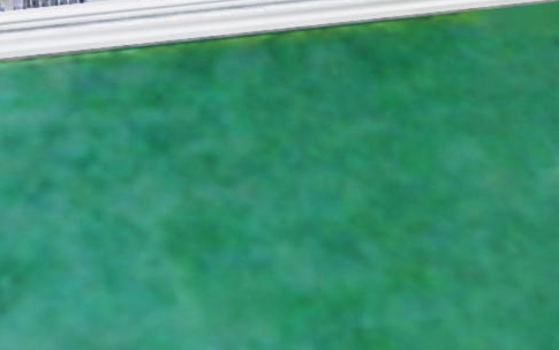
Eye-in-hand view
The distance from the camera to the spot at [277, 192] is 257 millimetres.
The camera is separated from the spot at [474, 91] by 279 millimetres.
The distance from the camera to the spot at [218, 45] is 291 millimetres.
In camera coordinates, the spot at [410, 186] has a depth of 258 millimetres.
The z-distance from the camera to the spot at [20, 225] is 252 millimetres.
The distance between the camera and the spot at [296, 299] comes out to 237 millimetres.
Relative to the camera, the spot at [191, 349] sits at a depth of 230 millimetres.
